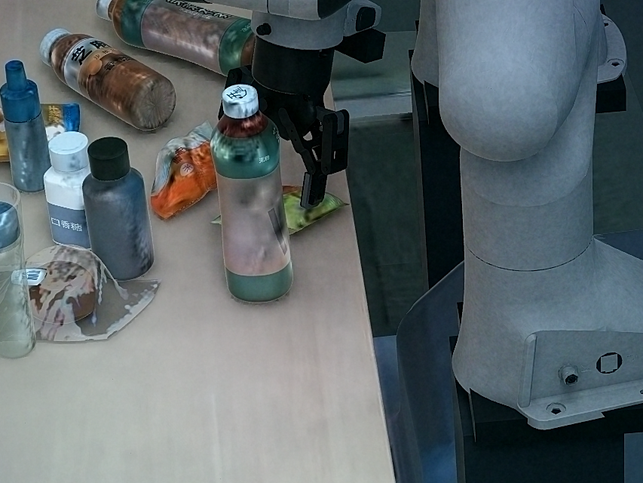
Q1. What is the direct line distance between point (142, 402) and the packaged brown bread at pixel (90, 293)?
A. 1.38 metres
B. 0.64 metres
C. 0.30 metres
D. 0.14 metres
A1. D

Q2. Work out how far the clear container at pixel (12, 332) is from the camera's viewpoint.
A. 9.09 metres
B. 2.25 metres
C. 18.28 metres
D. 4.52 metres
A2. B

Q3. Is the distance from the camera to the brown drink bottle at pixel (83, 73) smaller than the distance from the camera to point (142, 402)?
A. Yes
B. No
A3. B

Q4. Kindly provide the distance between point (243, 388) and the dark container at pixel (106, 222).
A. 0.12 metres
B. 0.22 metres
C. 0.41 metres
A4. B

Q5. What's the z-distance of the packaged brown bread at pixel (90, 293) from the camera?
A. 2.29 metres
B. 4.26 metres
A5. A

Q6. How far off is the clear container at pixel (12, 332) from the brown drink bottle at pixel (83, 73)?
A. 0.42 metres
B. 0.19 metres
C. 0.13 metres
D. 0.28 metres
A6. A

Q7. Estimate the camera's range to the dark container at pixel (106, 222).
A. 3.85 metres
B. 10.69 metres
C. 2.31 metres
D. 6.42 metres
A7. C

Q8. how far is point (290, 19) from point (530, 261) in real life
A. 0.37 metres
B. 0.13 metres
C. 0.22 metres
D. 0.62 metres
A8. A

